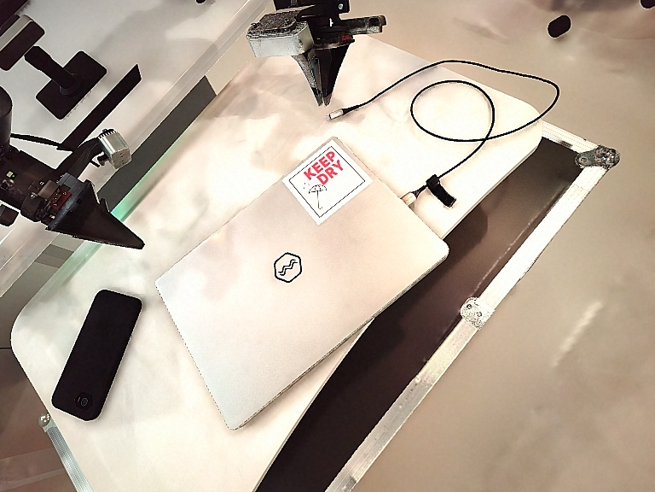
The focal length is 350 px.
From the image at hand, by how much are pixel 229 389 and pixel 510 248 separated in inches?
18.75

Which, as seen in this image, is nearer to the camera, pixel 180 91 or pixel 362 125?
pixel 362 125

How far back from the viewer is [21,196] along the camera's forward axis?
364 mm

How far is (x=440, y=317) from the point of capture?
0.565 m

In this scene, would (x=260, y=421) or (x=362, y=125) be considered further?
(x=362, y=125)

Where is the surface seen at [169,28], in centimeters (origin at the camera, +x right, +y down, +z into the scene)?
(-25.5, -34.9, 55.9)

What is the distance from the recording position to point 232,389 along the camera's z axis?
0.401m

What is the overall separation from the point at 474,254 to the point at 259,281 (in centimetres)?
36.4

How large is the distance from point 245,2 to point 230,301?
1.529ft

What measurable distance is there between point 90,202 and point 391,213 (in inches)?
13.11

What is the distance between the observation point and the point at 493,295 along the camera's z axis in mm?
555

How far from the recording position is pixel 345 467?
0.528 m

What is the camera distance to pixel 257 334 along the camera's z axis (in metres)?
0.415

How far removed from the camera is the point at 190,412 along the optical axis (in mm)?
429

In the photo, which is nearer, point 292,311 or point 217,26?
point 292,311

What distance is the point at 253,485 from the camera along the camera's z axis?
1.261 ft

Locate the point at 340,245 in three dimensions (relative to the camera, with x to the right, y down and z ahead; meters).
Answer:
(0.016, -0.001, 0.425)
